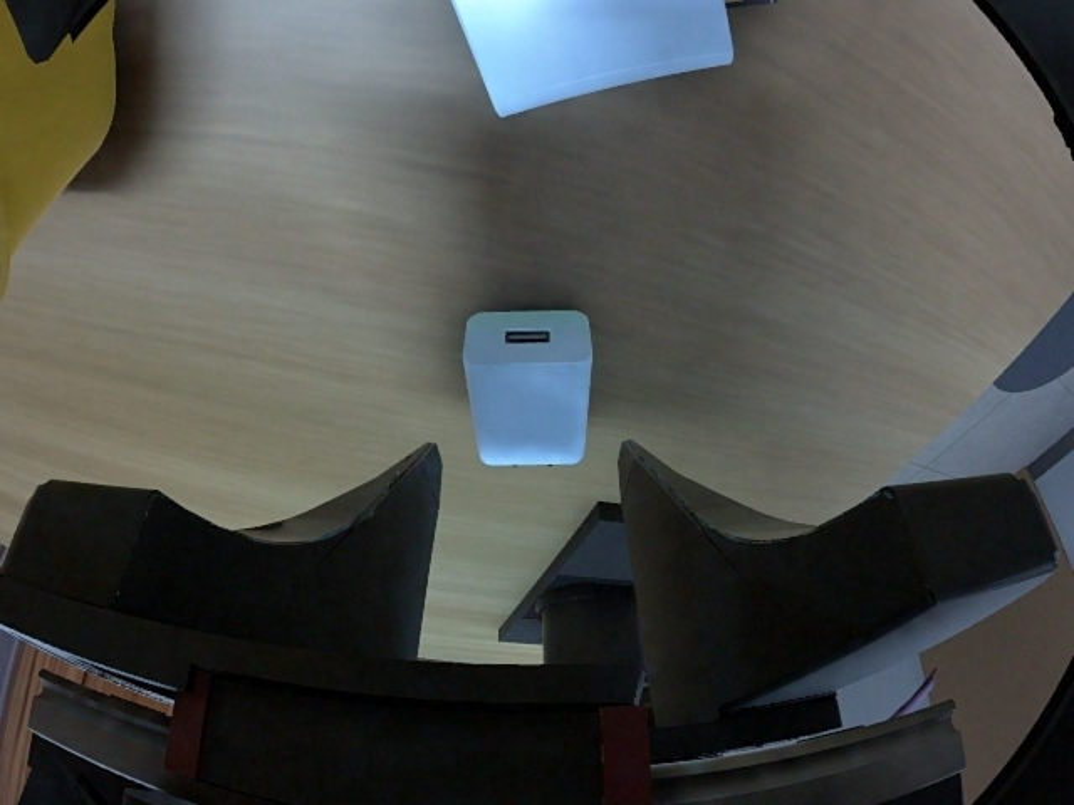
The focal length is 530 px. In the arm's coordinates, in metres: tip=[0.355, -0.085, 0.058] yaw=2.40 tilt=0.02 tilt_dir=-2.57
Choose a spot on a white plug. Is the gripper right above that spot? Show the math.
White plug: at (541, 358)
Going straight down, the gripper lands at: (527, 401)
Offset right in the picture ≈ 0.004 m
Offset up in the picture ≈ 0.015 m
Picture right, in the arm's axes = (cos(yaw), sin(yaw)) = (cos(2.40), sin(2.40)) = (-0.737, 0.675)
Picture up, in the arm's axes = (-sin(yaw), cos(yaw)) = (-0.675, -0.737)
Move = offset right · picture right + offset up · picture up = 0.004 · (-0.737, 0.675) + 0.015 · (-0.675, -0.737) = (-0.013, -0.008) m
New position = tip + move = (0.355, -0.085) + (-0.013, -0.008) = (0.342, -0.093) m
Length of the move = √((-0.013)² + (-0.008)²) = 0.015 m
Lined up (within 0.02 m)? 0.015 < 0.02, so yes
